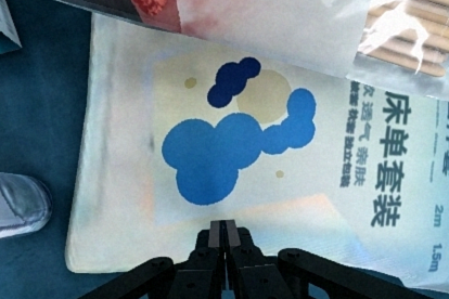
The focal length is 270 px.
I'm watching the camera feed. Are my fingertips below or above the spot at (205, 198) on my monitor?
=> Below.
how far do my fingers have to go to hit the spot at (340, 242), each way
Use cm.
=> 7.9 right, 1.5 down, 2.9 forward
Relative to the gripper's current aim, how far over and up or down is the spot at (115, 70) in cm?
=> 7.2 left, 9.8 up
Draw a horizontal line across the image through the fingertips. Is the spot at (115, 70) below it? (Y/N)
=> N.
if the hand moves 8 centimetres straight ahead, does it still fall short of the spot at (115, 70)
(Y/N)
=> N.
